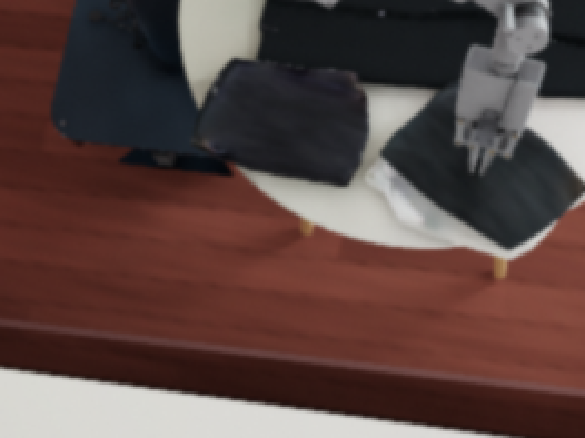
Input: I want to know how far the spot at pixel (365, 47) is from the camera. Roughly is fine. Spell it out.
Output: One hundred sixty-eight centimetres.
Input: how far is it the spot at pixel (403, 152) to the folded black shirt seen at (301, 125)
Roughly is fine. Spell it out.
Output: Sixteen centimetres.
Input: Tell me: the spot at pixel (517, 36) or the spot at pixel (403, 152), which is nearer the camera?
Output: The spot at pixel (517, 36).
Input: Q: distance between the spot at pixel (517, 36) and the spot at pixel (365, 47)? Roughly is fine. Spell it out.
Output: Fifty-one centimetres.
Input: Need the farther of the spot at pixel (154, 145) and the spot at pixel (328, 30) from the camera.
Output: The spot at pixel (154, 145).
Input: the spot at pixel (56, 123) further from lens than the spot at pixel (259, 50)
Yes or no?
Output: Yes.
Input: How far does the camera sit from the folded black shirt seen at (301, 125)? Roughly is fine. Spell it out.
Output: One hundred sixty-one centimetres.
